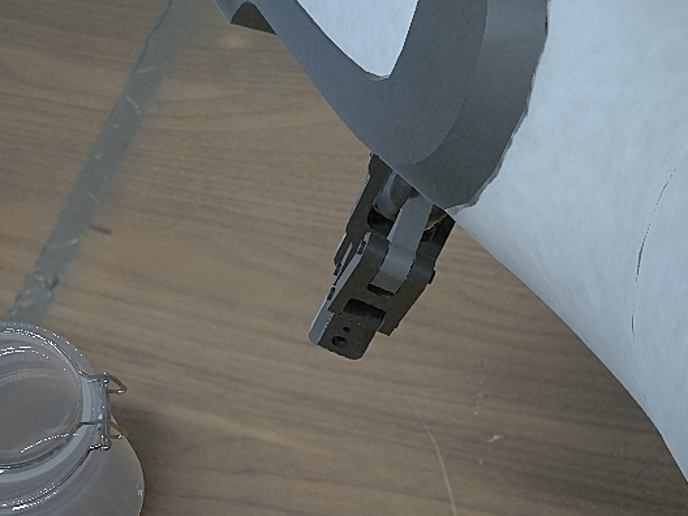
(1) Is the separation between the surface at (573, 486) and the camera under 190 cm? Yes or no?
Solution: Yes.
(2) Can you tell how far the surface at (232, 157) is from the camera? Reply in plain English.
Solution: Measured from the camera, the surface at (232, 157) is 118.6 cm away.
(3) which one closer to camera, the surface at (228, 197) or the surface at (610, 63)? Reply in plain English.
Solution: Looking at the surface at (228, 197) and the surface at (610, 63), what sits nearer the lens is the surface at (610, 63).
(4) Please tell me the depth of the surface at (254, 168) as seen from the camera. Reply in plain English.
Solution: Along the camera's viewing axis, the surface at (254, 168) is 117.8 cm out.
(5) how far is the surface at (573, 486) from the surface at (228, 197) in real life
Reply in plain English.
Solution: The 3D distance between the surface at (228, 197) and the surface at (573, 486) comes to 23.8 cm.
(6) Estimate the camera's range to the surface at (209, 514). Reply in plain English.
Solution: From the lens, the surface at (209, 514) is about 108.4 cm away.
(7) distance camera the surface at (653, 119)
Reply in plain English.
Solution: The surface at (653, 119) has a depth from the camera of 44.8 cm.
